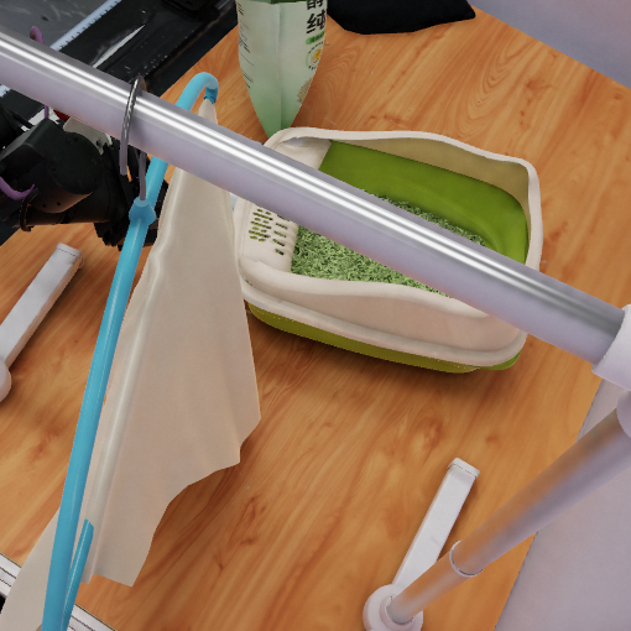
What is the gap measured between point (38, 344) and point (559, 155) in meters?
0.789

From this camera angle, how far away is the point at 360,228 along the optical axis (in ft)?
1.005

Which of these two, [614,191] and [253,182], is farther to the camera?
[614,191]

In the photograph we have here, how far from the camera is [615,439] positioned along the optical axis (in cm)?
32.9

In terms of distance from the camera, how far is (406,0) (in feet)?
4.105

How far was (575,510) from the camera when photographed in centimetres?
75.9

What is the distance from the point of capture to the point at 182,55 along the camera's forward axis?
1135 millimetres

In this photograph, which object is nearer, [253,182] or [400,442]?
[253,182]

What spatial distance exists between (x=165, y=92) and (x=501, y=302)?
2.950 ft

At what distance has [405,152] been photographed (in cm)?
96.8

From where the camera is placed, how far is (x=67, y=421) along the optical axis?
0.806 meters

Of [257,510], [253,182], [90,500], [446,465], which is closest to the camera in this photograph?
[253,182]

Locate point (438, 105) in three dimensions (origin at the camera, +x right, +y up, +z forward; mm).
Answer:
(185, 314, 1161)

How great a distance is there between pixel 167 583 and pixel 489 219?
608 millimetres

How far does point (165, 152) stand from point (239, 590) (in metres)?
0.543

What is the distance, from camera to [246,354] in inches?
26.97

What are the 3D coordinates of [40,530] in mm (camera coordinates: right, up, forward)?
(-275, -214, 743)

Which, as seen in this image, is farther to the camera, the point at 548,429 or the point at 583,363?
the point at 583,363

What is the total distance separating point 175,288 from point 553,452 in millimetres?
562

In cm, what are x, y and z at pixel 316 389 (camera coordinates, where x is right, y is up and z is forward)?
(0.1, -8.6, 87.8)

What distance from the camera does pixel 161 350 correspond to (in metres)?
0.493

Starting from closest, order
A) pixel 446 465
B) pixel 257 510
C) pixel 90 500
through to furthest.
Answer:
pixel 90 500
pixel 257 510
pixel 446 465

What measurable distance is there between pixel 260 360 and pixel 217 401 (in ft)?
0.770
